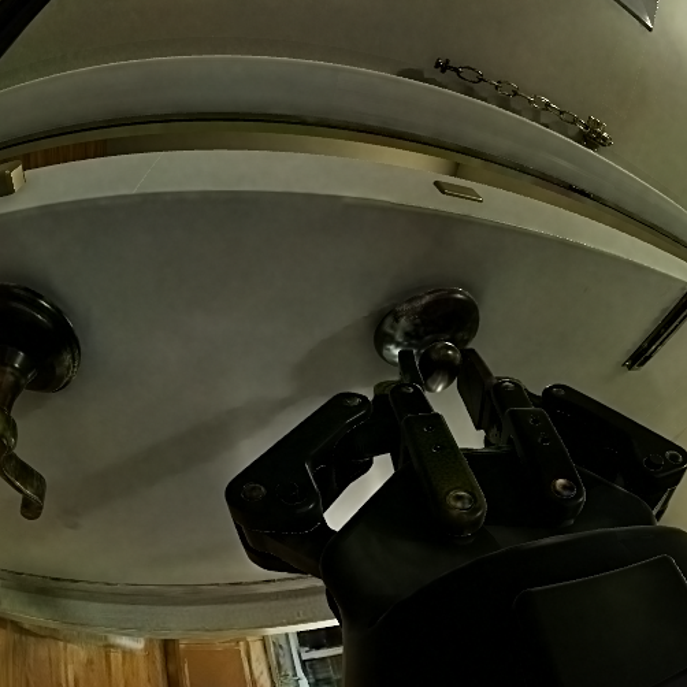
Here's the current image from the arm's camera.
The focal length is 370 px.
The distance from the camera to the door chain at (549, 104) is 245 mm.
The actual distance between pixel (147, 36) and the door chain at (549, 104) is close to 331 mm.
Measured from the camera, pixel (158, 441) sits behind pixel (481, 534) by 149 mm.
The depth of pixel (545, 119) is 268 mm.
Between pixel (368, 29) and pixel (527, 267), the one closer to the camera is pixel (527, 267).
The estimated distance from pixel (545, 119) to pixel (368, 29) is 183 mm.
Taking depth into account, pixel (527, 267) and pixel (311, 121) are 198 mm apart.
